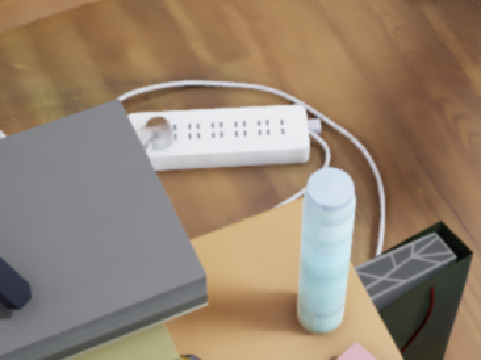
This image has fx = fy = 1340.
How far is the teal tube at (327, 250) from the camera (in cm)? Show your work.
Actual size ≈ 3.1 cm
Opposite edges: (300, 249), (350, 252)
Size in pixels = √((350 − 300)² + (252 − 249)²) = 50 px
Distance = focal length × actual size ÷ size in pixels = 1340 × 3.1 ÷ 50 = 83.1 cm
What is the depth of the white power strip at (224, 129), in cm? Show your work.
Actual size ≈ 7.0 cm
Opposite edges: (223, 109), (226, 166)
Size in pixels = √((226 − 223)² + (166 − 109)²) = 57 px
Distance = focal length × actual size ÷ size in pixels = 1340 × 7.0 ÷ 57 = 164.6 cm
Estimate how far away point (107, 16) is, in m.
1.703
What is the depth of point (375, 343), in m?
0.910
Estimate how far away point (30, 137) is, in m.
0.869
